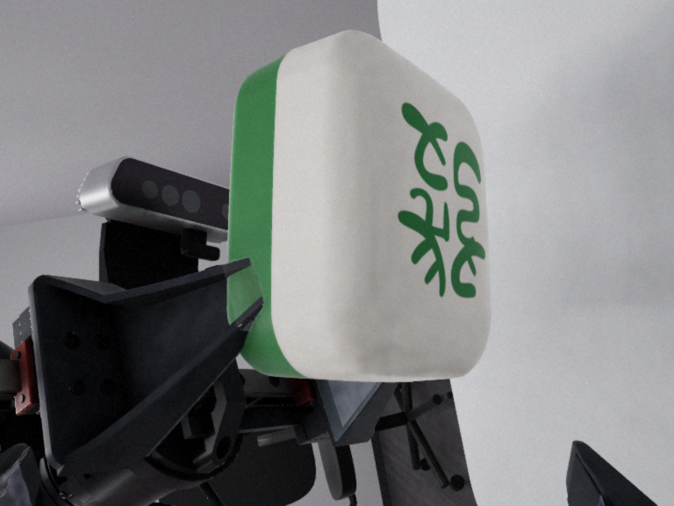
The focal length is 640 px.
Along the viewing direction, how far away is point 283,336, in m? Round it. 0.17 m.
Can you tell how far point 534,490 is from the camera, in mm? 408 mm.
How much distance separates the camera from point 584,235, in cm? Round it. 31 cm.
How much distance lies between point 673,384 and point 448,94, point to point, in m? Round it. 0.16 m.
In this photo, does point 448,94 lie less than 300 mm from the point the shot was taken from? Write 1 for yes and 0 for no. 1
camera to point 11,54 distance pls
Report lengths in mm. 1315 mm.
